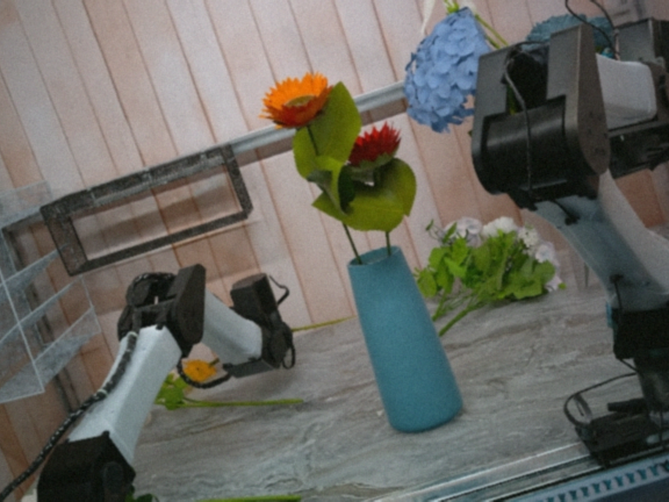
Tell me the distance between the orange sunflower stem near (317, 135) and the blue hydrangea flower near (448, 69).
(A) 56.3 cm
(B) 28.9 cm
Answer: B
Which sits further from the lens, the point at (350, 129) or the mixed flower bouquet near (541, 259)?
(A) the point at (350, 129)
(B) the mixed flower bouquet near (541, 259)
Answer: B
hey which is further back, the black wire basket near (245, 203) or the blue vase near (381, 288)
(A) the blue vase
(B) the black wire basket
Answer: B
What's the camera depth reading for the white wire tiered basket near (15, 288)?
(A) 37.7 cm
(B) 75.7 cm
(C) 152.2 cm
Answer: C
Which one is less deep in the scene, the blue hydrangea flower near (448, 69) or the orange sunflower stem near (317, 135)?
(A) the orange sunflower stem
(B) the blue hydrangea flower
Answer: A
